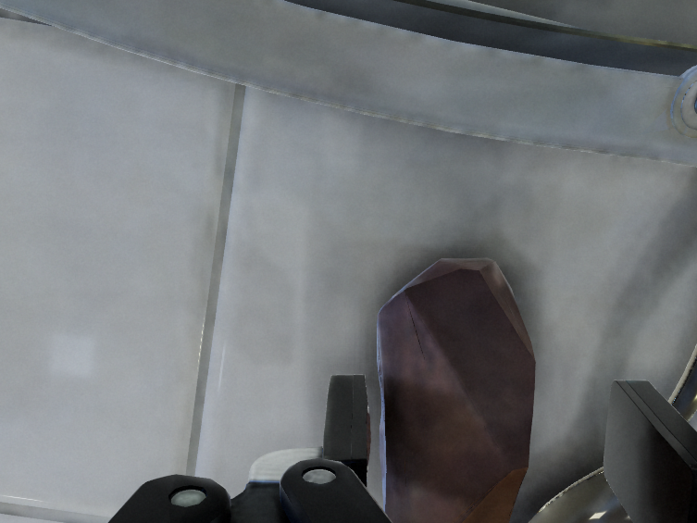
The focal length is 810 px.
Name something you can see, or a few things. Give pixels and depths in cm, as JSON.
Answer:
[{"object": "small brown block", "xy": [446, 479], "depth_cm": 15.6}]

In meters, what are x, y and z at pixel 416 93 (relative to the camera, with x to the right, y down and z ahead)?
(0.010, -0.025, 0.122)

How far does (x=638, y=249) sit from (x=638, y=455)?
4.9 centimetres

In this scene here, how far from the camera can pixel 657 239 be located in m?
0.18

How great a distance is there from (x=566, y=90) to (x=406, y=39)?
0.99 inches

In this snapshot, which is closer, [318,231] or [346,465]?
[346,465]

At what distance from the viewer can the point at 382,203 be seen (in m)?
0.17

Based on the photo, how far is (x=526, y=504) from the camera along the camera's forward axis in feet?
0.64

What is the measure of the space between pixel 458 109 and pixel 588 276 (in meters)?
0.07

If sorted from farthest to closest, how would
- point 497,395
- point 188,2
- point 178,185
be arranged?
1. point 178,185
2. point 497,395
3. point 188,2

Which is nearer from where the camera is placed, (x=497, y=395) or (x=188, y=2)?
(x=188, y=2)

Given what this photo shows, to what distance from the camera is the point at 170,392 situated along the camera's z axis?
0.600 feet

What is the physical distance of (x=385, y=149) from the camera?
0.555 feet

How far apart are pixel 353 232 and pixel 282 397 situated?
0.04m

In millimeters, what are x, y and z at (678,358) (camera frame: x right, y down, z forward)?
(74, 22, 185)

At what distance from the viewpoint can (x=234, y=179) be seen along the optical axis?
0.560 ft

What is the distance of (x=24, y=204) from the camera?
6.67 inches

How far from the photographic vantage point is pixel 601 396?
0.614 feet
